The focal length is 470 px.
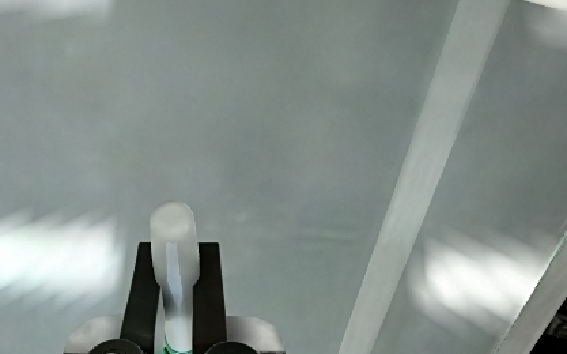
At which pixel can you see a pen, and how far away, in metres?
(169,226), 0.089 metres

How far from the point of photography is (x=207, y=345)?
3.86 inches

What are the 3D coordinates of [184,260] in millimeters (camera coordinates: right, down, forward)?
(-21, 17, 98)

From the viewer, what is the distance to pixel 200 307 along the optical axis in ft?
0.349

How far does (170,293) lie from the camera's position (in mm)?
111

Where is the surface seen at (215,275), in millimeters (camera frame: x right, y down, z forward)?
(-18, 24, 116)

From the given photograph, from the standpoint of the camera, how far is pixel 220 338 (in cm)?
9.9

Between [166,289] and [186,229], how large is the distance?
27mm

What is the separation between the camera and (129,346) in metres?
0.090

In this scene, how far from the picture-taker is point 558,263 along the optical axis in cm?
36.0

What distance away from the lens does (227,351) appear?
0.093m

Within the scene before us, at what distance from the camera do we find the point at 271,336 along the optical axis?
10.4cm
